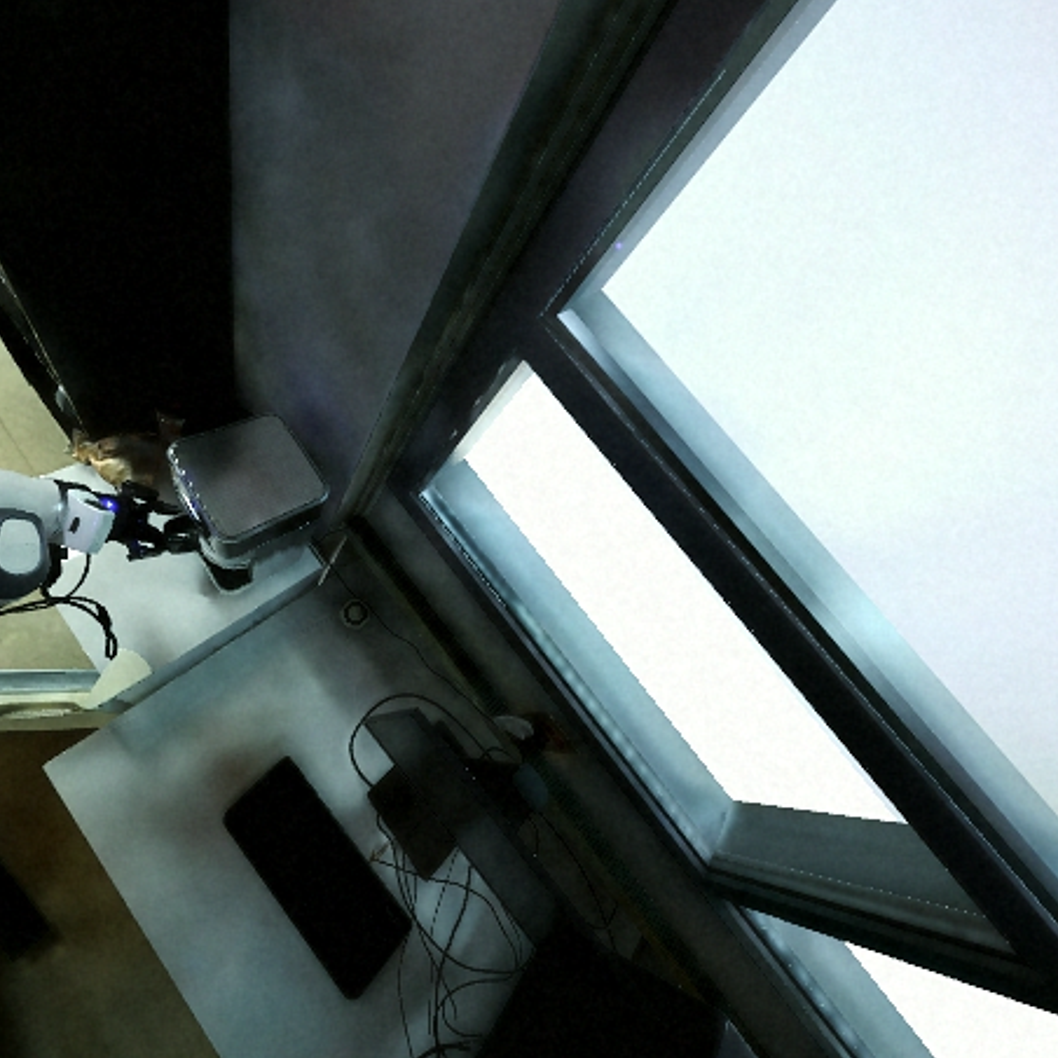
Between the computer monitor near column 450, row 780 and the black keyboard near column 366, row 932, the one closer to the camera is the computer monitor.
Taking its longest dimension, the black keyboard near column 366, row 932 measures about 45.6 cm.
